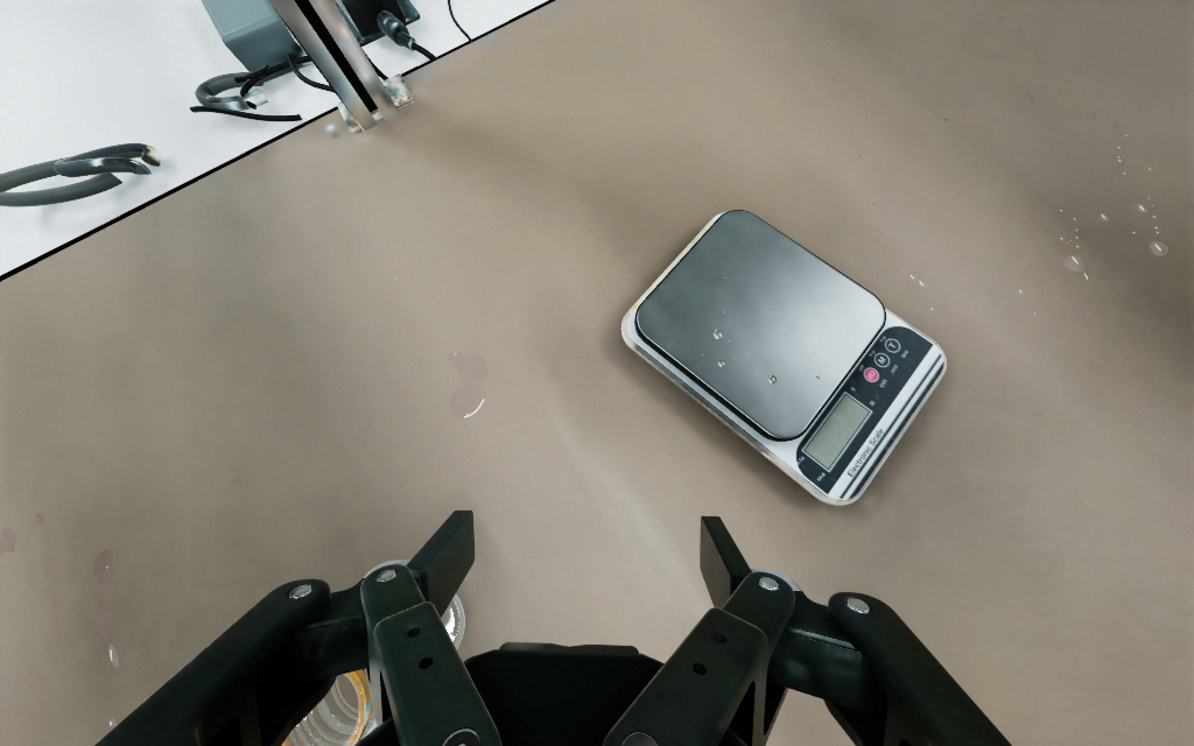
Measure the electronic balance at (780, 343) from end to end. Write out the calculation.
Actual size ≈ 20.2 cm
Edge pixels: (675, 258), (899, 439)
Size in the image = √((899 − 675)² + (439 − 258)²) = 288 px
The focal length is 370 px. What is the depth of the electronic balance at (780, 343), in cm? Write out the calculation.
Depth = focal length × actual size ÷ size in the image = 370 × 20.2 ÷ 288 = 26.0 cm
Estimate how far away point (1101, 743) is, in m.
0.229
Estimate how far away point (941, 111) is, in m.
0.348
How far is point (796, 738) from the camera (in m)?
0.235
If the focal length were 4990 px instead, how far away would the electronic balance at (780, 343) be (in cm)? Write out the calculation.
Depth = focal length × actual size ÷ size in the image = 4990 × 20.2 ÷ 288 = 350.0 cm
